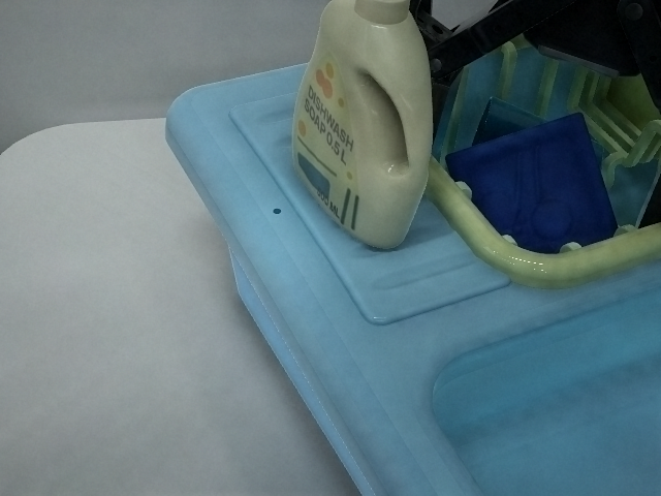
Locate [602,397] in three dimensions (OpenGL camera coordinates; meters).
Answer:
(0.103, -0.056, -0.400)

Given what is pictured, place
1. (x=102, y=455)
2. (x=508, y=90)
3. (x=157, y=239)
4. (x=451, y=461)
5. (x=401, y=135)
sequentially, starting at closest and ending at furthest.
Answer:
(x=451, y=461), (x=401, y=135), (x=102, y=455), (x=508, y=90), (x=157, y=239)

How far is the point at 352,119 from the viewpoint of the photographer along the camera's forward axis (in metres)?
0.340

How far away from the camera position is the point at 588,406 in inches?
15.63

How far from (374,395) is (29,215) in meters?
0.253

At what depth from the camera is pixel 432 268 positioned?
1.187 feet

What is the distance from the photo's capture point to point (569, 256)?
360mm

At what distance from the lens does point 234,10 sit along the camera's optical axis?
0.541 m

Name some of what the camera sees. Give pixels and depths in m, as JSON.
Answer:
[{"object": "yellow green dish rack", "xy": [569, 260], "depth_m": 0.359}]

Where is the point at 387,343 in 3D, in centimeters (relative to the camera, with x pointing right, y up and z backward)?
(1.8, -3.0, -33.7)

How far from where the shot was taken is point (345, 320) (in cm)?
34.2

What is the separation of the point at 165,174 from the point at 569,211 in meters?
0.227

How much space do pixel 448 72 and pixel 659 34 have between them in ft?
0.258

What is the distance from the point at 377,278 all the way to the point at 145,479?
0.129m

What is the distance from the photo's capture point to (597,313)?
1.191 feet

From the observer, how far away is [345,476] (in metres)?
0.416

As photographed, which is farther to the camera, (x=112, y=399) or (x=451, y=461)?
(x=112, y=399)

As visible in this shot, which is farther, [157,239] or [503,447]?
[157,239]
